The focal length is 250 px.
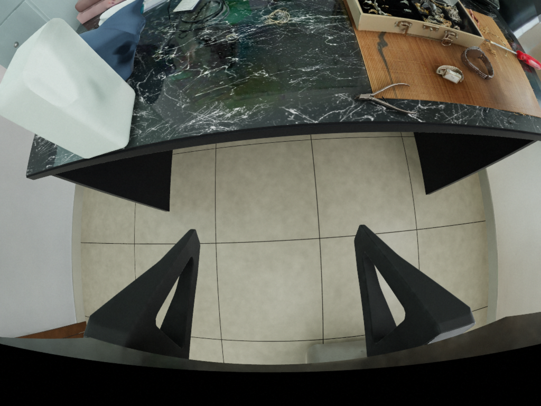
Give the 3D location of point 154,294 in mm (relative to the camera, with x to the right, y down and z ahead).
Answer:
(-43, 33, 80)

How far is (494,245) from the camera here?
855 mm

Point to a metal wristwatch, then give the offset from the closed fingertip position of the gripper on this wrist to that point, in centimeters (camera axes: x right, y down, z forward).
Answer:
(469, 53), offset (37.4, -30.1, 16.7)

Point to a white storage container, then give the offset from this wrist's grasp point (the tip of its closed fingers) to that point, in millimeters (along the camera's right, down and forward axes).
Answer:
(85,121), offset (-252, -126, 122)

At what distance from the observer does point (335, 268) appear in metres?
1.000

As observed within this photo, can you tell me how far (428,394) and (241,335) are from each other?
1.142 m

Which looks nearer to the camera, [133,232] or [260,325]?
[260,325]

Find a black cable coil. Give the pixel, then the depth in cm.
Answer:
[212, 17], 39.0 cm

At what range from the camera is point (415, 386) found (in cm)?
1.5

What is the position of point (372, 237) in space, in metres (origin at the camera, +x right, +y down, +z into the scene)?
(0.050, 0.017, 0.114)

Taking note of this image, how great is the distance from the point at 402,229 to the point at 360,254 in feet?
3.353

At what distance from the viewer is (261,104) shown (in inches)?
13.42

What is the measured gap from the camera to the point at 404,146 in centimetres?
105.4

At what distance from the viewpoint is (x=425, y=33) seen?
318 millimetres

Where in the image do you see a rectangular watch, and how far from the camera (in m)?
(451, 73), 0.296 m

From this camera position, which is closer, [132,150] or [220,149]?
[132,150]

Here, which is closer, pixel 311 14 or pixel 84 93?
pixel 84 93

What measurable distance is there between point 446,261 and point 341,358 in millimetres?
665

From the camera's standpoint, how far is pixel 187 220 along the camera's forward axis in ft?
3.648

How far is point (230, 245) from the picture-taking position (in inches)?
42.09

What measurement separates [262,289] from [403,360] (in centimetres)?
107.0

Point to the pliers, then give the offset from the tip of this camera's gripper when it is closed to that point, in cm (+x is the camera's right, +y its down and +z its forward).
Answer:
[392, 107], offset (17.3, -15.5, 17.7)
